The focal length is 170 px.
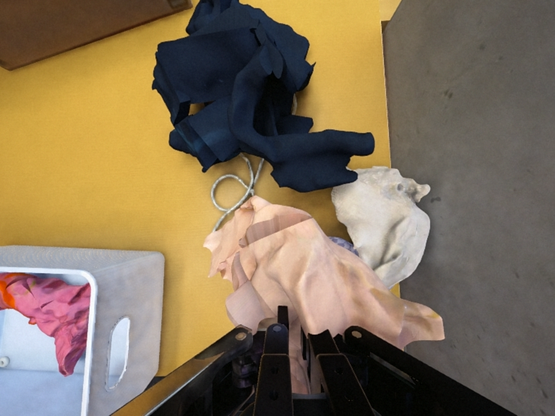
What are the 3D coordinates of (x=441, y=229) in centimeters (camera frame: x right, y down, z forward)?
(26.5, 3.4, 27.9)

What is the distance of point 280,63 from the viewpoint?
20.5cm

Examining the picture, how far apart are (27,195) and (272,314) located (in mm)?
644

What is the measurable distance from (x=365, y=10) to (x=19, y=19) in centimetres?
71.4

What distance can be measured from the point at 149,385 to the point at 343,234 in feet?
5.278

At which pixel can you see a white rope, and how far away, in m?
[253, 181], 0.386 m

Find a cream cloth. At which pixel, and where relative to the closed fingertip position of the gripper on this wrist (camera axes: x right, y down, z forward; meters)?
(374, 210), offset (0.150, -0.076, 0.148)

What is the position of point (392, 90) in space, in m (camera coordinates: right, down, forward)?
(0.251, -0.258, 0.379)

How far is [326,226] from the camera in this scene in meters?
0.387

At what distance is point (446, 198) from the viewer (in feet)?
0.883

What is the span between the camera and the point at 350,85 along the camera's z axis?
39.6 centimetres

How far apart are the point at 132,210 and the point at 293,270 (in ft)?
1.466

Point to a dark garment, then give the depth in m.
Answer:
[239, 50], 0.223 m

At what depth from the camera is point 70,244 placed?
0.394 metres

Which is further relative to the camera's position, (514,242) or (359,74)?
(359,74)

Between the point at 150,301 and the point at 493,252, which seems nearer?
the point at 493,252

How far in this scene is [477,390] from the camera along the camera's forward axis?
0.784ft

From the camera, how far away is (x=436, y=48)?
273mm

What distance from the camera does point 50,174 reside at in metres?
0.400

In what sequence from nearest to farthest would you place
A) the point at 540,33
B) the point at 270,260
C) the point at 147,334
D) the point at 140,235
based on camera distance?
the point at 270,260 → the point at 540,33 → the point at 147,334 → the point at 140,235
